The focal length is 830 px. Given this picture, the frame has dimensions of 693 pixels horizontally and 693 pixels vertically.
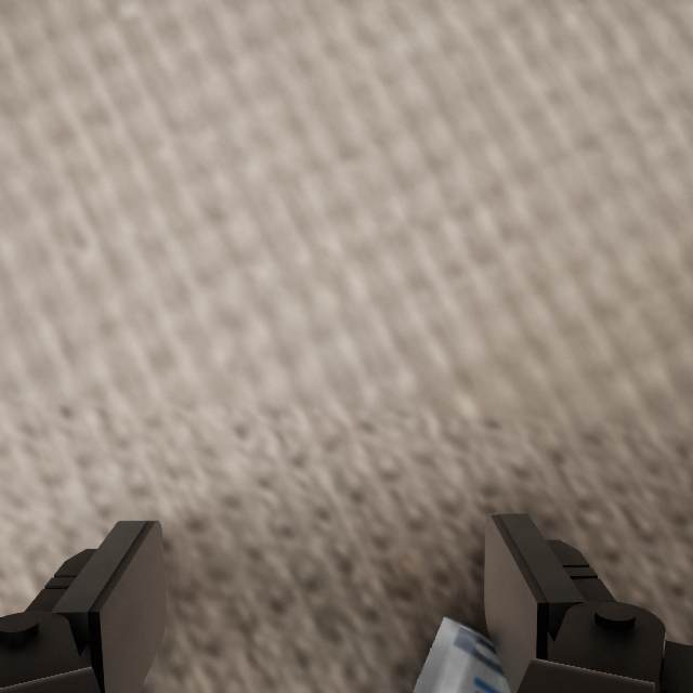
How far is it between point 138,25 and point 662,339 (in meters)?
0.13

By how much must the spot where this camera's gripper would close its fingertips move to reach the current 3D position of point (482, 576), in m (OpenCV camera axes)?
(0.030, 0.005, 0.016)

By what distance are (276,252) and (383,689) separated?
0.09m

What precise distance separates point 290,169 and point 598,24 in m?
0.08

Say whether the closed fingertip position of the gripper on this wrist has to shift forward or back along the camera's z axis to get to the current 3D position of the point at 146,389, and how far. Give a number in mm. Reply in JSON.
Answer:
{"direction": "forward", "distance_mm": 23}

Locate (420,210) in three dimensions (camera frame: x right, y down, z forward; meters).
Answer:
(0.016, -0.029, 0.178)

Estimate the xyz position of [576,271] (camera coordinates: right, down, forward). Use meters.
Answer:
(0.048, -0.016, 0.175)

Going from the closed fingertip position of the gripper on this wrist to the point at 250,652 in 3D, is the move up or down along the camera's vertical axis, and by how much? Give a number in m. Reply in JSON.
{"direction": "down", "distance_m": 0.019}

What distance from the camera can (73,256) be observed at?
0.18m

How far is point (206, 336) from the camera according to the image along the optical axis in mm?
173

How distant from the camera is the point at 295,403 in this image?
170 mm

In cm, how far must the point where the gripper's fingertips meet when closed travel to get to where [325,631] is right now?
2.0

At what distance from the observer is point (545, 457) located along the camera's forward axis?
16.7cm

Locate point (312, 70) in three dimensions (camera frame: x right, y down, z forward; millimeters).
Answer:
(-8, -61, 184)

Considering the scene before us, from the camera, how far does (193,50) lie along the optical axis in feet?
0.61

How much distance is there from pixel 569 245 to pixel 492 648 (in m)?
0.08

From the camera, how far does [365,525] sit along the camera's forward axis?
165 mm

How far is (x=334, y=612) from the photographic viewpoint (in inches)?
6.39

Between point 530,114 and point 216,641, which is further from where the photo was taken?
point 530,114

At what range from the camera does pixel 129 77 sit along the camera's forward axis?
0.605ft

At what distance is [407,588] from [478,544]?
0.054 ft

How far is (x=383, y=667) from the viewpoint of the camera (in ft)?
0.53

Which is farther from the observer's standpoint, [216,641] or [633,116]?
[633,116]

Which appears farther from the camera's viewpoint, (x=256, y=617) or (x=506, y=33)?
(x=506, y=33)

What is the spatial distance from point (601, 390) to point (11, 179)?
0.434 ft
